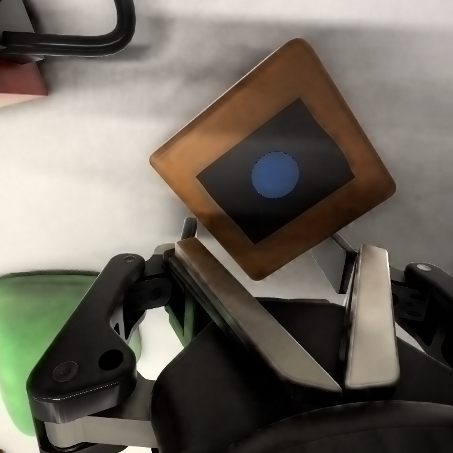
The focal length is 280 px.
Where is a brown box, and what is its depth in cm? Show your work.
Location: (276, 151)
Endpoints: (201, 222), (351, 110)
Apparent span = √((351 - 201)² + (222 - 110)²) = 187 px
Actual span ≈ 8.5 cm
Depth = focal length · actual span / apparent span = 280 · 8.5 / 187 = 12.7 cm
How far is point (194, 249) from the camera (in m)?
0.106
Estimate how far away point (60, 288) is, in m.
0.177
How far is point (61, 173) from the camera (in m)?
0.175
